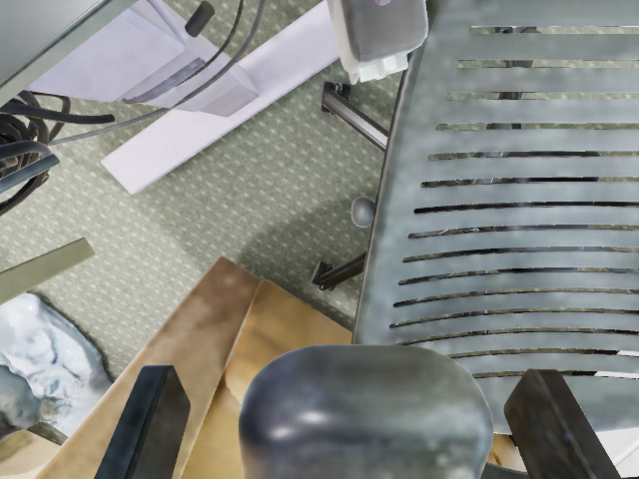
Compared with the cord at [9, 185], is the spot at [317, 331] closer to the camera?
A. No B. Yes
A.
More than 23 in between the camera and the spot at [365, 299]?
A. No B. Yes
A.
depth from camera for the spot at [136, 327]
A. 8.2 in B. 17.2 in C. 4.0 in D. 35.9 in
D.
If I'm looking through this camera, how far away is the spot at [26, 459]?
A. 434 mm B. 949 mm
B.
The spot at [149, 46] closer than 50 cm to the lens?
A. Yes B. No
A.
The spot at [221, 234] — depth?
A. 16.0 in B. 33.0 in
B.
